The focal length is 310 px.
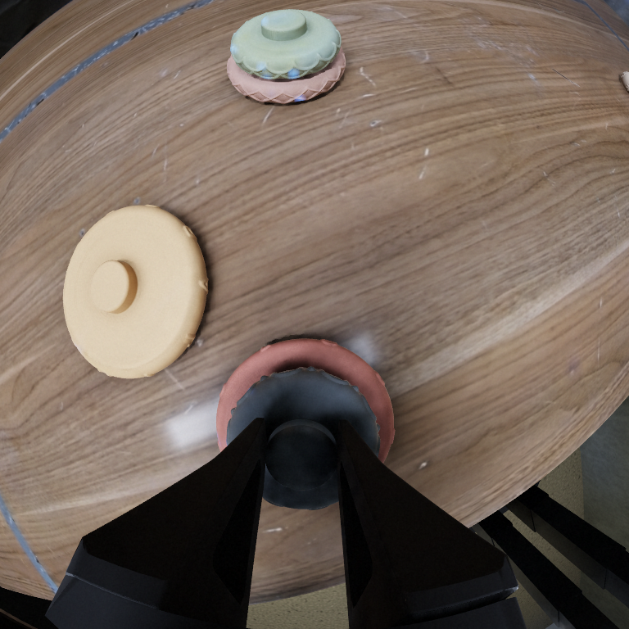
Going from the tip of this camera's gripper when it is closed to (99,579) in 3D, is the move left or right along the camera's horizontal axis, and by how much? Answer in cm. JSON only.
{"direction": "left", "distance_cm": 2.7}

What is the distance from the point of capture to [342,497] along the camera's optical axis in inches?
3.36

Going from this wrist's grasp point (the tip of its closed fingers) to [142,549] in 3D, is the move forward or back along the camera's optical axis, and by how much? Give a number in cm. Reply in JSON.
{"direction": "back", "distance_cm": 7.2}

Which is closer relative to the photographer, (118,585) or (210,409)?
(118,585)

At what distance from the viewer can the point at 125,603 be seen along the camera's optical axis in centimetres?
2.3

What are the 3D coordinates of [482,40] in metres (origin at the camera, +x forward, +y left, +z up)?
(0.165, -0.147, 0.239)

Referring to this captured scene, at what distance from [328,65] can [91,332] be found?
0.202 metres

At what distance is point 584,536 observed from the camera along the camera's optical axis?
0.267 m

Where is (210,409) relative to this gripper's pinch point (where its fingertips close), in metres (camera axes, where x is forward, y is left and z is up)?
(0.044, 0.050, -0.007)

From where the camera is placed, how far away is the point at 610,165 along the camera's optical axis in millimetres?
160

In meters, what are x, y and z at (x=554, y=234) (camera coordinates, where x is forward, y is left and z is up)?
(0.156, -0.158, 0.052)

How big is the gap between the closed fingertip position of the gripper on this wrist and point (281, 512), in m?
0.080

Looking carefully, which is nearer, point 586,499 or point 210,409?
point 210,409

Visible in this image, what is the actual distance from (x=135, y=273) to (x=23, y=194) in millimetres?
166

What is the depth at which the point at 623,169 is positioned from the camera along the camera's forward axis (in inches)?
6.32

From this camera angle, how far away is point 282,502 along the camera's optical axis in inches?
4.22

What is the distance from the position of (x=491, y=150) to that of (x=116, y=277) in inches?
9.04

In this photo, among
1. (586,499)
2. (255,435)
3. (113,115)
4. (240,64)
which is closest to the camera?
(255,435)

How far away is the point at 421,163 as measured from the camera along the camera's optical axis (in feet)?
0.515

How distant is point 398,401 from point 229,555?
4.28 inches

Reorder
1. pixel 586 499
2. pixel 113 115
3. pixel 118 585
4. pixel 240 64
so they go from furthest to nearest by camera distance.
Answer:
pixel 586 499, pixel 113 115, pixel 240 64, pixel 118 585

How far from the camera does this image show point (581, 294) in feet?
0.505

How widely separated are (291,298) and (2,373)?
0.774 ft

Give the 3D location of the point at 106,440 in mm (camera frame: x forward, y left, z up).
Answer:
(148, 126, -76)

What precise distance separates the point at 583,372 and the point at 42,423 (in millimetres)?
374

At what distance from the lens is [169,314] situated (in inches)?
5.29

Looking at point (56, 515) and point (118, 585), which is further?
point (56, 515)
